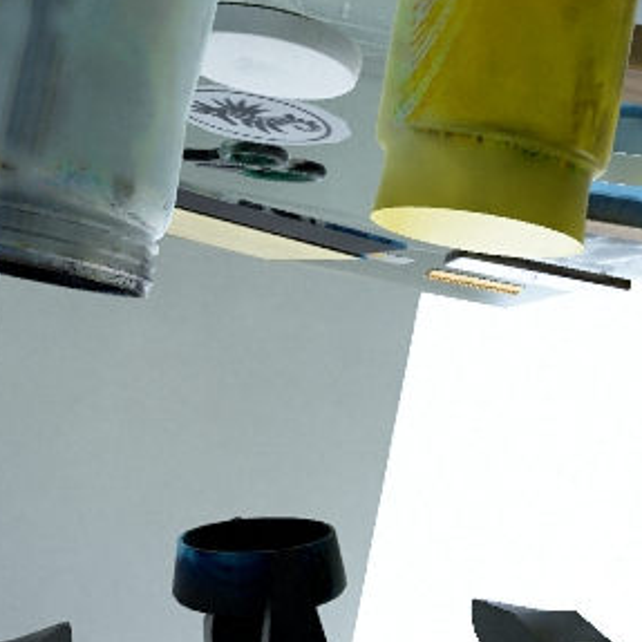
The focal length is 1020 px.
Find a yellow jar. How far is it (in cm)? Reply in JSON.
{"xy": [517, 148], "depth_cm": 23.3}
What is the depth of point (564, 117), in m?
0.232
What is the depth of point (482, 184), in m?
0.233
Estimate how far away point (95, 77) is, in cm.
31.7
